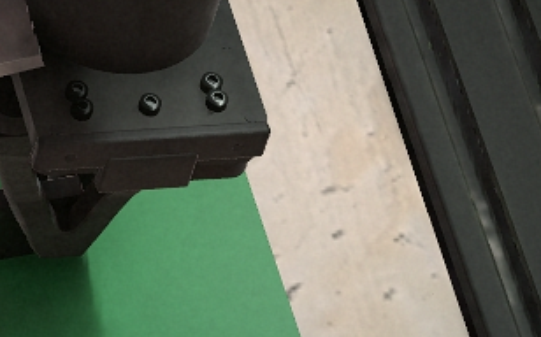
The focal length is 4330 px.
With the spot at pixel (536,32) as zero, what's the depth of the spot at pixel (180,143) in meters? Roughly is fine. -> -0.3 m
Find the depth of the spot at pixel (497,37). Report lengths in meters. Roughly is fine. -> 1.4 m
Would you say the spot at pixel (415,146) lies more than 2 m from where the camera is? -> No
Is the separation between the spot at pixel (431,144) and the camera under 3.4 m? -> Yes
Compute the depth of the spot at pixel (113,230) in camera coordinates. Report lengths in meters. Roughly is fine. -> 1.3 m
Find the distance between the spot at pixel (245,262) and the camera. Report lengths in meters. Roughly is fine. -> 1.3 m
